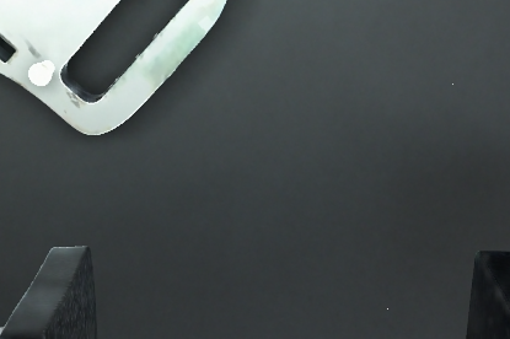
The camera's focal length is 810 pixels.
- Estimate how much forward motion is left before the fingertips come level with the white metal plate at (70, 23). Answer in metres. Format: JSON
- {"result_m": 0.32}
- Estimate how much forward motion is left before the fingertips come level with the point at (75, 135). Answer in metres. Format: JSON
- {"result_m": 0.34}
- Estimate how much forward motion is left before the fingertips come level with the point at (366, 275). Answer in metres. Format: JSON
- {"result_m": 0.35}
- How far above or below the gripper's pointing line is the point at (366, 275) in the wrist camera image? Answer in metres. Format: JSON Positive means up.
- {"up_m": -0.17}
